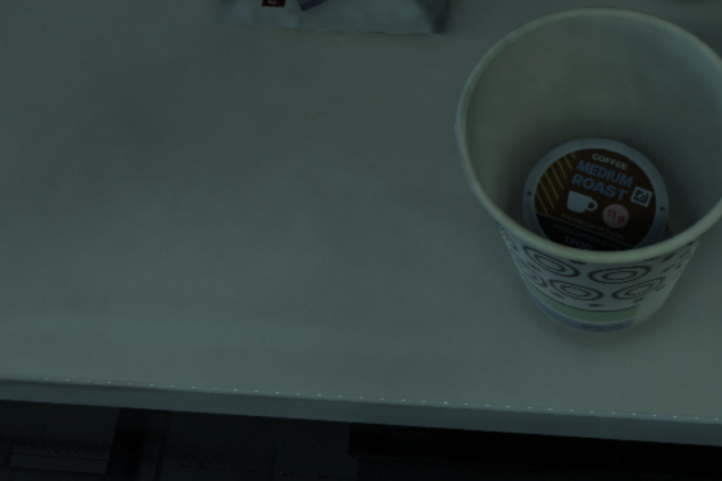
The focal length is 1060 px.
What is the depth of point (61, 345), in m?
0.435
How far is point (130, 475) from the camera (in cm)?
53.3
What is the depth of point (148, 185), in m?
0.465
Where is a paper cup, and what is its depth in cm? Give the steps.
Position in the image: (650, 107)
Edges: (515, 263), (678, 25)
Size in pixels = √((678 − 515)² + (263 − 25)²) = 288 px
Real size ≈ 9.3 cm
Depth = focal length × real size ÷ size in pixels = 1060 × 9.3 ÷ 288 = 34.2 cm
